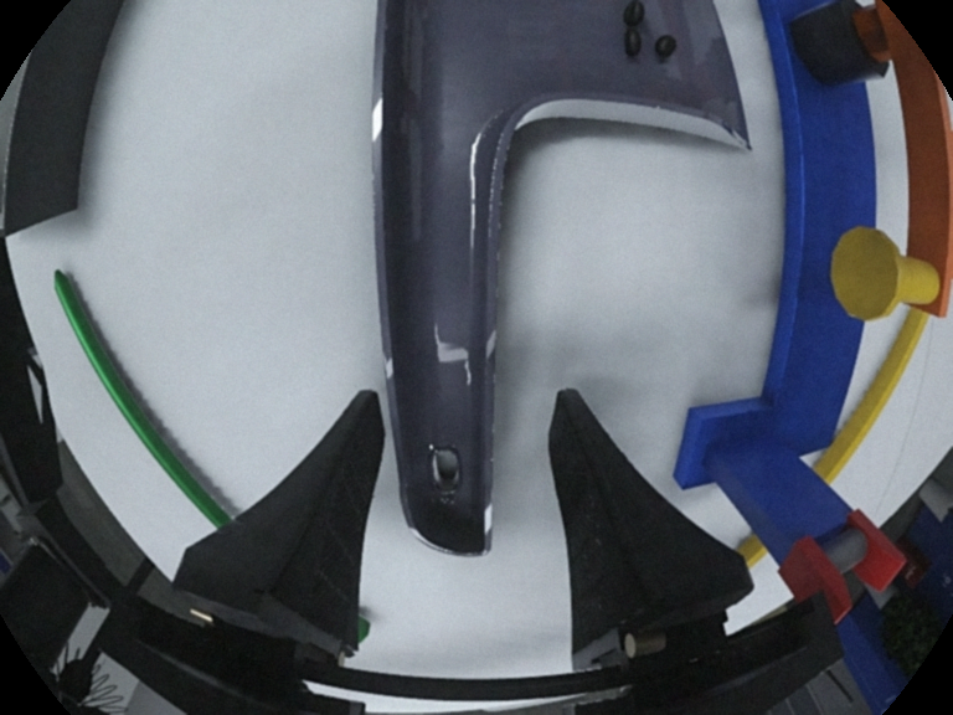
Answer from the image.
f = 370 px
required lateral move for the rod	Left
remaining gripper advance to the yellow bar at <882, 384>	0.01 m
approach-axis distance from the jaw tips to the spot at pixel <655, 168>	0.03 m
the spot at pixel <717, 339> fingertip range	0.10 m
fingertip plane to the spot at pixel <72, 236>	0.03 m
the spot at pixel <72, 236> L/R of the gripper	Left
